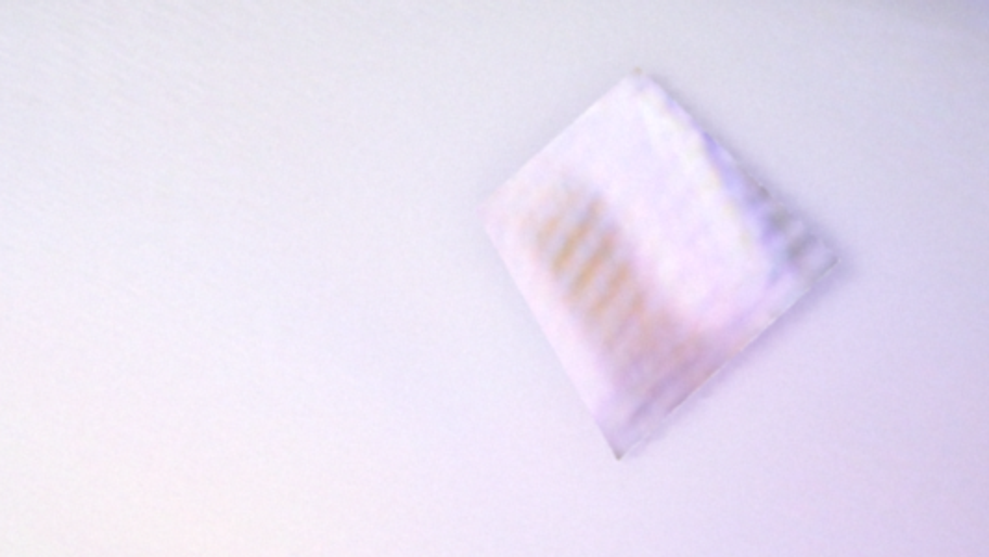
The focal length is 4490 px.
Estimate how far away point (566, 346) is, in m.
0.740
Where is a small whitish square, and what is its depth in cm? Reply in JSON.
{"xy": [628, 316], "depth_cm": 73.7}
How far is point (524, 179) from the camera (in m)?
0.747
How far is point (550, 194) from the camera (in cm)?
74.6
